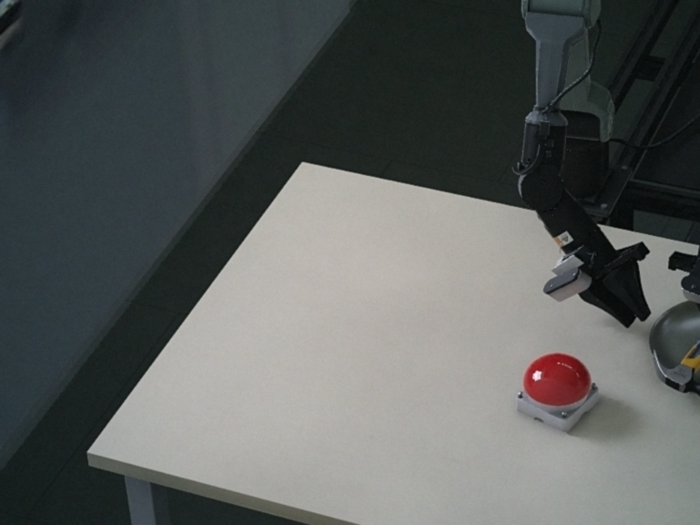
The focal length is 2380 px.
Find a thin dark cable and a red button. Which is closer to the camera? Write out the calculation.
Thin dark cable: at (674, 136), depth ≈ 365.8 cm
Red button: at (565, 378), depth ≈ 312.9 cm
Depths: 312.9 < 365.8
Closer: red button
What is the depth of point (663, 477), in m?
3.071
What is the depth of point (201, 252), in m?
4.728
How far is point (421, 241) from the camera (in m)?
3.489
